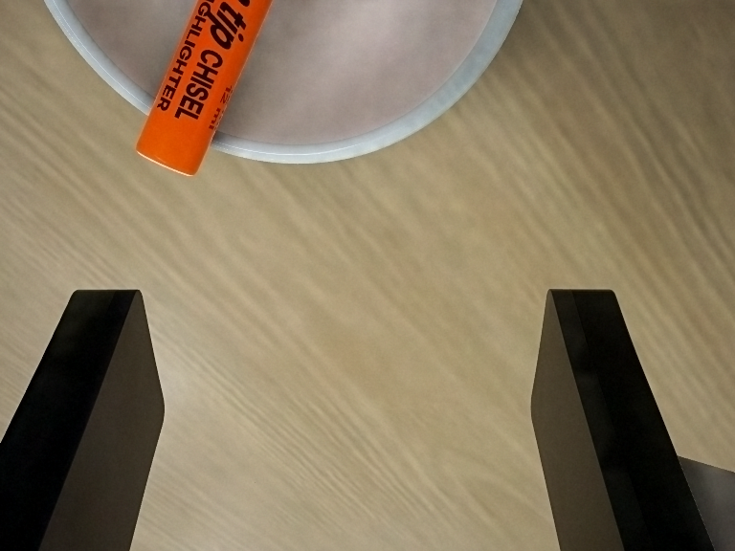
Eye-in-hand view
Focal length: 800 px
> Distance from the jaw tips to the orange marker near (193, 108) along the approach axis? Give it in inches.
4.7 in
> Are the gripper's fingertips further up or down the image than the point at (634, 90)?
Down
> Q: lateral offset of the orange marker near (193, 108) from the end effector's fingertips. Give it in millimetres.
43 mm to the left
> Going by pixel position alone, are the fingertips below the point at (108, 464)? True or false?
False
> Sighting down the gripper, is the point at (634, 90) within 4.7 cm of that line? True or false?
False
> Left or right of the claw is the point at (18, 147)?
Left
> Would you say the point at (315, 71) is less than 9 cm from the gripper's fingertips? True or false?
False
